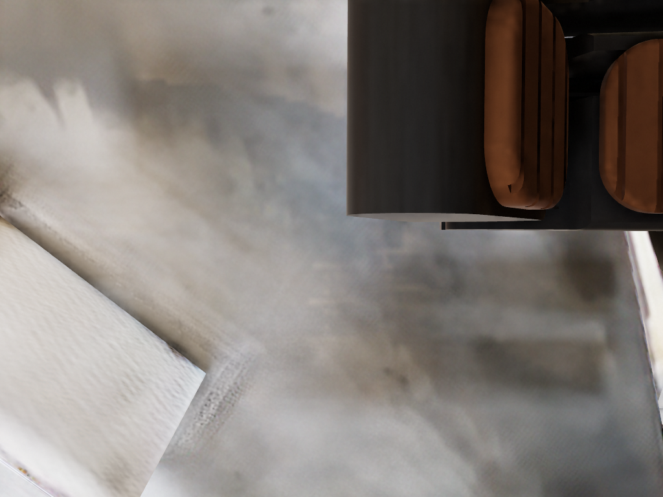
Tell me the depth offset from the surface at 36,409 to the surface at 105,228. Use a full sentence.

Seen from the camera, the surface at 105,228 lies further off than the surface at 36,409 by about 7.0 cm.

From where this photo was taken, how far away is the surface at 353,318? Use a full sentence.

The z-distance from the camera to the surface at 353,318 is 21.2 cm.

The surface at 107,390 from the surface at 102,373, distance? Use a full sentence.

The real-world distance between the surface at 107,390 and the surface at 102,373 is approximately 0.7 cm.

